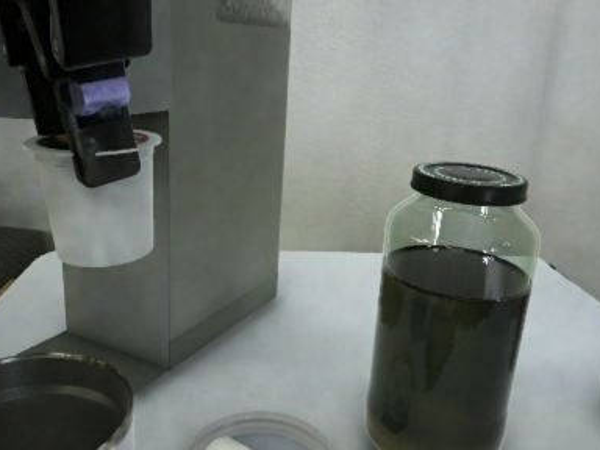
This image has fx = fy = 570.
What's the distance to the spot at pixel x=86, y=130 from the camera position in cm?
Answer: 20.0 centimetres.
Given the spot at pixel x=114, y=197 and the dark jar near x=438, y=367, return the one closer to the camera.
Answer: The spot at pixel x=114, y=197.
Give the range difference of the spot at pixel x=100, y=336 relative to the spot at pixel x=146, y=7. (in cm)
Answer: 29.2 centimetres.
